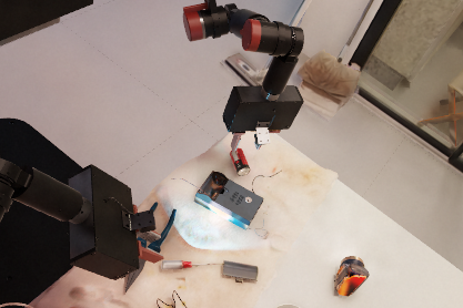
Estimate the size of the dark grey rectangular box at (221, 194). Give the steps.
True span ≈ 12.9 cm
Edges: (202, 184), (256, 214)
Span in pixels = √((256 − 202)² + (214 − 184)²) = 62 px
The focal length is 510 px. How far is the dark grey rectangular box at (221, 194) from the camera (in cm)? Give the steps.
Depth = focal length × true span ÷ span in pixels = 510 × 12.9 ÷ 62 = 106.1 cm
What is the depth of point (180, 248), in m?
0.995
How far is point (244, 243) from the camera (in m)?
1.052
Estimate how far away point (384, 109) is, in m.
2.764
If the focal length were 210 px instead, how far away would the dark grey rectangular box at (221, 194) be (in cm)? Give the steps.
Depth = focal length × true span ÷ span in pixels = 210 × 12.9 ÷ 62 = 43.7 cm
